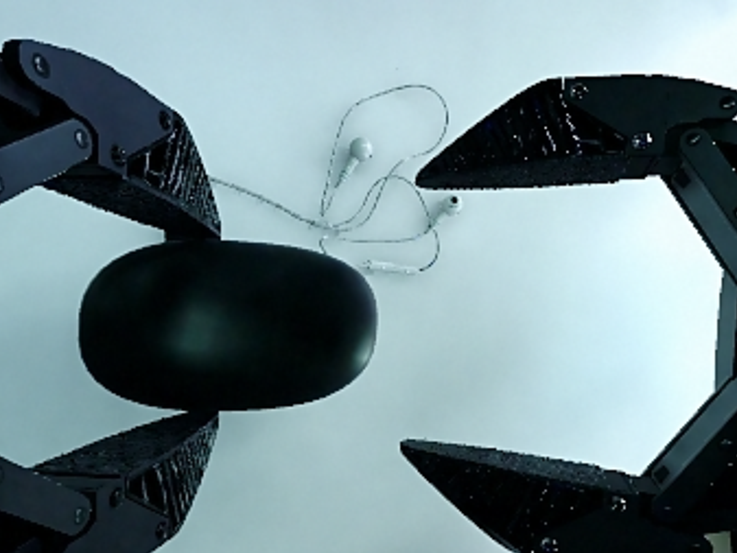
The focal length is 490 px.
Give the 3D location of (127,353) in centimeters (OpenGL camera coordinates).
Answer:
(-7.9, -2.7, -16.5)

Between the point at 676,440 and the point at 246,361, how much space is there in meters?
0.147

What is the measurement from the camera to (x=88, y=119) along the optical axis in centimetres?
11.5

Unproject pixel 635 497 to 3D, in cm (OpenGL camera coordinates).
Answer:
(8.0, -6.7, -13.4)

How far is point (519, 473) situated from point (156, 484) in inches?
4.25

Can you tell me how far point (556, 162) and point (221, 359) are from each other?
0.125m

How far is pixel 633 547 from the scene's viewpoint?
13.2 centimetres

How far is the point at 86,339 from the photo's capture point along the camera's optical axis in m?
0.172

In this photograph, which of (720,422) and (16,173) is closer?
(16,173)

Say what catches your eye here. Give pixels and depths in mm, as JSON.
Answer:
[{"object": "black mouse", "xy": [305, 346], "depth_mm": 171}]

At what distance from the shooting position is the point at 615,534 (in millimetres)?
134

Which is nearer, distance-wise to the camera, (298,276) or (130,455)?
(130,455)

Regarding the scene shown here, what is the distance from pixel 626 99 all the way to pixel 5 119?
15.9cm

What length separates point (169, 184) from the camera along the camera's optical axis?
0.476 feet

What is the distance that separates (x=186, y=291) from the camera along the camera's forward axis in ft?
0.548

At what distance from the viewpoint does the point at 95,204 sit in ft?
0.494

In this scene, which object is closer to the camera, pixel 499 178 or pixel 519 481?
pixel 519 481

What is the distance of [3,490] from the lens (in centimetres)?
8.8
